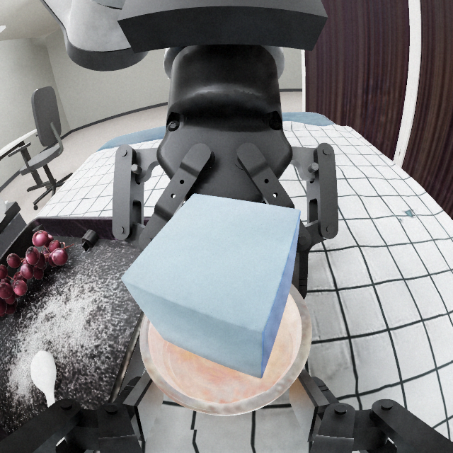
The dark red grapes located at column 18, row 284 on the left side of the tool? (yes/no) Yes
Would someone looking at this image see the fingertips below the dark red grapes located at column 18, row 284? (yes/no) Yes
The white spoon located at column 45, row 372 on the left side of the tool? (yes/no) Yes
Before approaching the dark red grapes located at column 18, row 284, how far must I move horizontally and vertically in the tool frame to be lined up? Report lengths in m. 0.23 meters to the left, then 0.03 meters up
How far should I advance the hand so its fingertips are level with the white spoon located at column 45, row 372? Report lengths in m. 0.03 meters
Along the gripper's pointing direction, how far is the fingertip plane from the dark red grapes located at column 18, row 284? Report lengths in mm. 70 millimeters
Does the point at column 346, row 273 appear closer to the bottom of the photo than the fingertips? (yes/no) No
